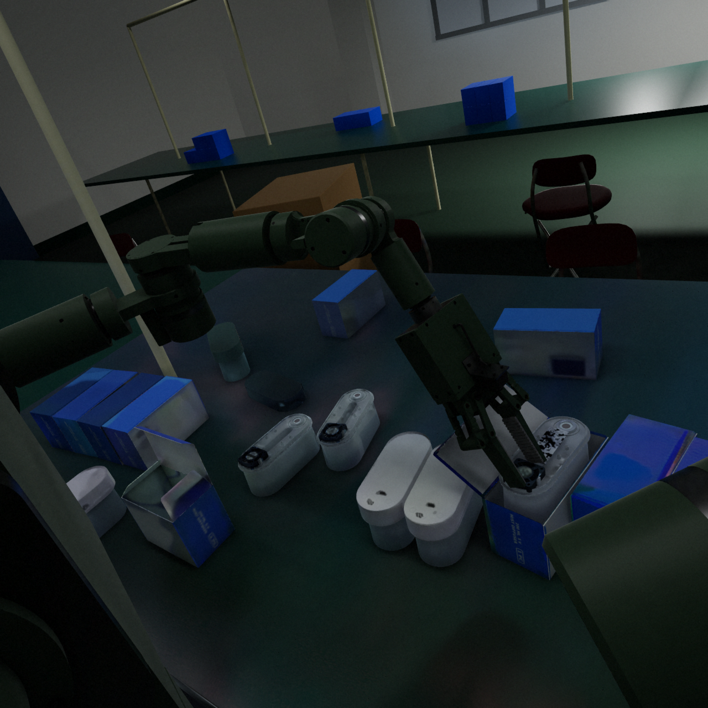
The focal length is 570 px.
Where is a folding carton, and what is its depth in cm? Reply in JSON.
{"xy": [555, 339], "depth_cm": 100.6}
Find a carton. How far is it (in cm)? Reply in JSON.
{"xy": [165, 489], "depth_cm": 96.2}
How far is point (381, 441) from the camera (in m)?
1.016
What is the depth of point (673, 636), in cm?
11.0
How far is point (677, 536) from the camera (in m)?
0.120
